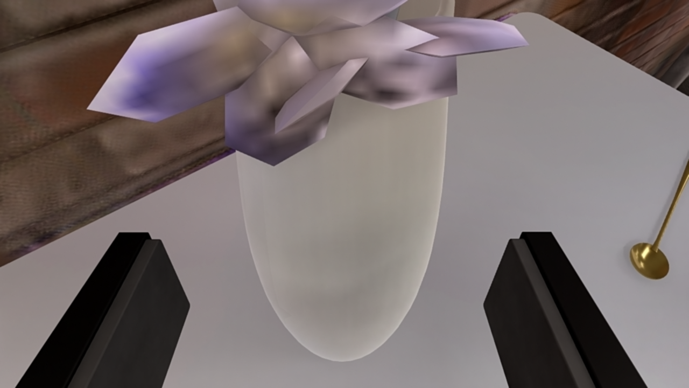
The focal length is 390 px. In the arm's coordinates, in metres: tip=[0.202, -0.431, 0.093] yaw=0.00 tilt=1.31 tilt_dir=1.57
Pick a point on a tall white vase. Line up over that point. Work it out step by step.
Tall white vase: pixel (339, 230)
Spot straight below the gripper: (339, 383)
Offset right in the picture ≈ 0.001 m
Offset up in the picture ≈ 0.009 m
Picture right, in the arm's axes = (cos(yaw), sin(yaw)) = (cos(0.00), sin(0.00)) = (1.000, 0.000)
Picture up, in the arm's axes = (-sin(yaw), cos(yaw)) = (0.000, 1.000)
Move = offset right × picture right + offset up × picture up = 0.001 × (1.000, 0.000) + 0.009 × (0.000, 1.000) = (0.001, 0.009) m
Target = tip + move = (0.202, -0.431) + (0.001, 0.009) = (0.203, -0.422) m
Length of the move = √(0.001² + 0.009²) = 0.009 m
Lined up before moving (within 0.02 m)? 0.009 < 0.02, so yes
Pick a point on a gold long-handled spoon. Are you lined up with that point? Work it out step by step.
Gold long-handled spoon: pixel (651, 265)
Spot straight below the gripper: (339, 383)
Offset right in the picture ≈ 0.220 m
Offset up in the picture ≈ 0.076 m
Picture right, in the arm's axes = (cos(yaw), sin(yaw)) = (cos(0.00), sin(0.00)) = (1.000, 0.000)
Picture up, in the arm's axes = (-sin(yaw), cos(yaw)) = (0.000, 1.000)
Move = offset right × picture right + offset up × picture up = 0.220 × (1.000, 0.000) + 0.076 × (0.000, 1.000) = (0.220, 0.076) m
Target = tip + move = (0.202, -0.431) + (0.220, 0.076) = (0.422, -0.355) m
Length of the move = √(0.220² + 0.076²) = 0.233 m
Lined up (within 0.02 m)? 0.233 ≥ 0.02, so no
